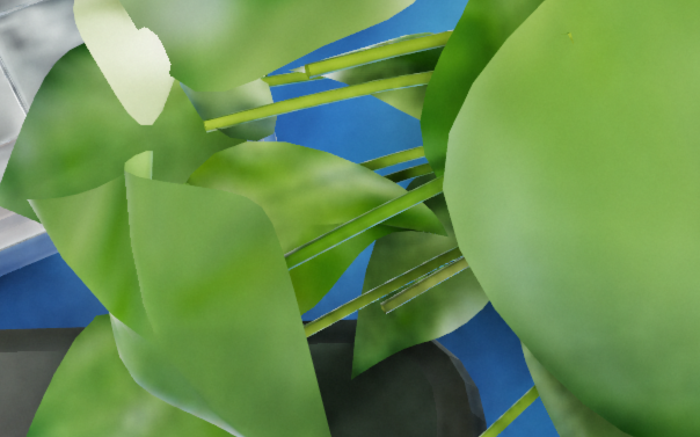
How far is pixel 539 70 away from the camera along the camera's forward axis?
0.563 ft

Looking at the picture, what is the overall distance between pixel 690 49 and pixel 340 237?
0.068 m

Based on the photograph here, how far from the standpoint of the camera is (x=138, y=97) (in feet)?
0.645

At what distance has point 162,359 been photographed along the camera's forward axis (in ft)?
0.641

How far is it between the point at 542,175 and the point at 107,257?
8.0cm

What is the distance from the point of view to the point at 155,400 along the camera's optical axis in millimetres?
275

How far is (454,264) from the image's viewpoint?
0.866 feet

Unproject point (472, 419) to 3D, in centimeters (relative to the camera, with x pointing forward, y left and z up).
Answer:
(33.8, -3.5, -5.7)

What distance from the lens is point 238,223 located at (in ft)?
0.618

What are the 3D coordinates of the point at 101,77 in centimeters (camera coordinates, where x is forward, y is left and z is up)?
(29.8, 6.1, 3.5)

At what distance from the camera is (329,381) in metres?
0.344

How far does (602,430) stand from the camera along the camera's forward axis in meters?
0.208

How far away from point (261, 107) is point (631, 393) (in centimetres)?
10.6

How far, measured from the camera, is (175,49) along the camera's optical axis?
0.202m

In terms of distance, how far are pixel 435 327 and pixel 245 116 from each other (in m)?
0.092

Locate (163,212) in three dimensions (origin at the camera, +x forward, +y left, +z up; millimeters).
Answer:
(191, 29, 1)

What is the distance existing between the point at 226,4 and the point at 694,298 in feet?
0.316
